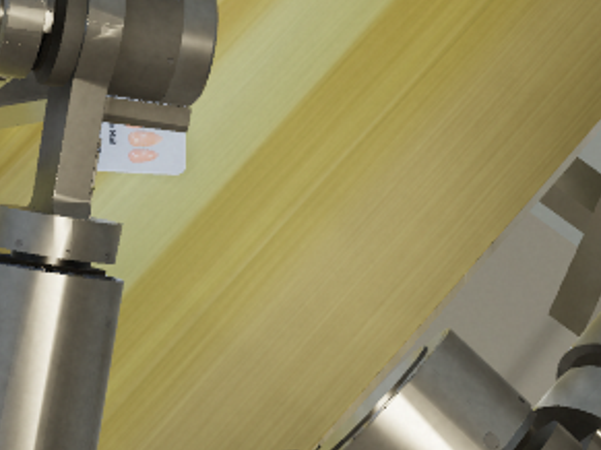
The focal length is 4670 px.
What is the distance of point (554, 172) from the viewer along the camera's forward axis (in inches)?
101.45

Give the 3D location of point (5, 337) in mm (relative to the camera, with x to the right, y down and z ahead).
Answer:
(-136, 52, 2153)

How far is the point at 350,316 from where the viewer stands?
2.509 meters

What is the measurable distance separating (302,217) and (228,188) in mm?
43

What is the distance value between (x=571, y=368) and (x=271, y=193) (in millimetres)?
636

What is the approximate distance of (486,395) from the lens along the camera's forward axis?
184.1cm

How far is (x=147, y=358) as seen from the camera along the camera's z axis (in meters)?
2.476

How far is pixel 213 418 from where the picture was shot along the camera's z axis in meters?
2.465

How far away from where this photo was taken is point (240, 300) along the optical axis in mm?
2503

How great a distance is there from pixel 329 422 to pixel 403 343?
65 mm

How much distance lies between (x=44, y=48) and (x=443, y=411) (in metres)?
0.403

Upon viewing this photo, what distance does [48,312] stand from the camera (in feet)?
7.054

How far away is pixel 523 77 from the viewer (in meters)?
2.603

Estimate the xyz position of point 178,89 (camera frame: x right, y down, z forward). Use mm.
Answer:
(-57, -63, 2174)

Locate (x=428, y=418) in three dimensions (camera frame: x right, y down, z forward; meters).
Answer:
(0.050, 0.075, 1.826)

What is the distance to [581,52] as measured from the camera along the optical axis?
2617 mm
